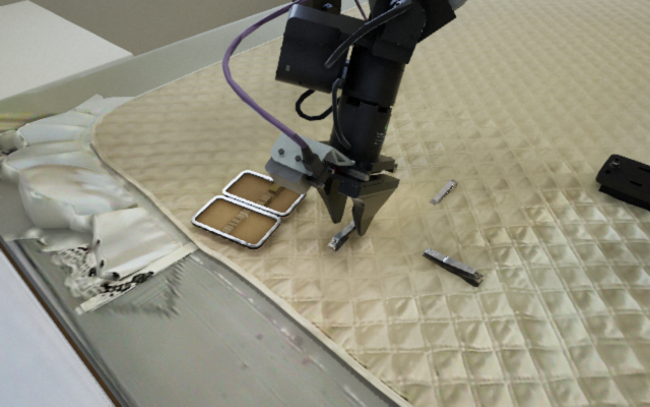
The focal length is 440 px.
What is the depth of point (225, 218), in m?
0.57
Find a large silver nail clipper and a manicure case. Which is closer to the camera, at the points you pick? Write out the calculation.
Large silver nail clipper: pixel (474, 276), depth ≈ 47.9 cm
Manicure case: pixel (248, 222), depth ≈ 56.1 cm
Compare the depths: 47.9 < 56.1
Closer to the camera: large silver nail clipper
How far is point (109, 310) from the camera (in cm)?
48.2
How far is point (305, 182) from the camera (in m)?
0.40
